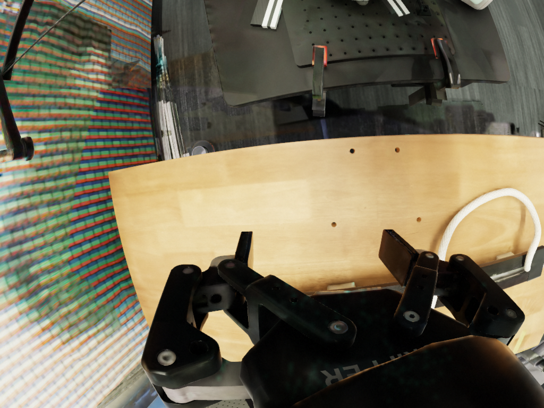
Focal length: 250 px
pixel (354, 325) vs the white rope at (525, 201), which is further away white rope at (525, 201)
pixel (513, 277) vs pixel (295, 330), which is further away pixel (513, 277)
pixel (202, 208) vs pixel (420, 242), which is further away pixel (202, 208)
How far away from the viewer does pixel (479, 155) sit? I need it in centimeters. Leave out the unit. 34.8
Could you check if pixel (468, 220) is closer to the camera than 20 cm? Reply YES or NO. NO
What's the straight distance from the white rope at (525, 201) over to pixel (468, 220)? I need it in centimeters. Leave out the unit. 13.9
